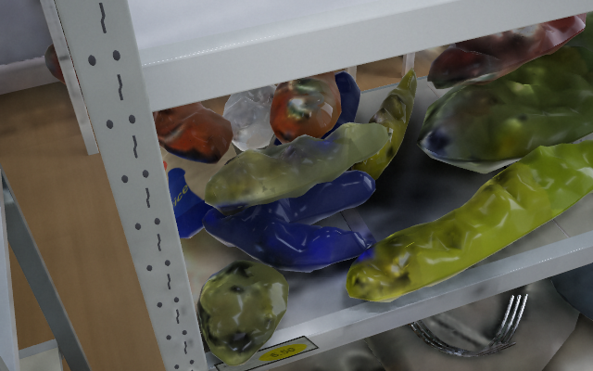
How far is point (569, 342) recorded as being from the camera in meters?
1.366

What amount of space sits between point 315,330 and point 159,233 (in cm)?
31.5

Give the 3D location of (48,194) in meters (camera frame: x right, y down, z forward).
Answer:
(-0.937, 0.033, 2.481)

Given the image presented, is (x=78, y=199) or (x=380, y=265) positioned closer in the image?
(x=380, y=265)

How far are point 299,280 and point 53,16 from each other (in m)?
1.707

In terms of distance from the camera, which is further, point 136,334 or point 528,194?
point 136,334

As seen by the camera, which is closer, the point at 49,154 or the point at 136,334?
the point at 136,334

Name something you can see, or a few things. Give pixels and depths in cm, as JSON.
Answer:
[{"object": "curved metal wires", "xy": [498, 345], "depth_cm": 132.1}]

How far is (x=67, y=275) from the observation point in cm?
218.5

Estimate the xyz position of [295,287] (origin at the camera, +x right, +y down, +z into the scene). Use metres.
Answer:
(-0.002, 0.142, 0.916)

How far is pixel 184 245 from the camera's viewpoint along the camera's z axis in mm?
980

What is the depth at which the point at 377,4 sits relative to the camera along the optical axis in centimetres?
57.2

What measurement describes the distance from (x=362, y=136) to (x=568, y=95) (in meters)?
0.405

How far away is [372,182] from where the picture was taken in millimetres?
979

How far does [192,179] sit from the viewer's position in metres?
0.960

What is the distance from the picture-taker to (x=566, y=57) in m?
1.160

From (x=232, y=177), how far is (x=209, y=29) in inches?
12.96

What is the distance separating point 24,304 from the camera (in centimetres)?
209.9
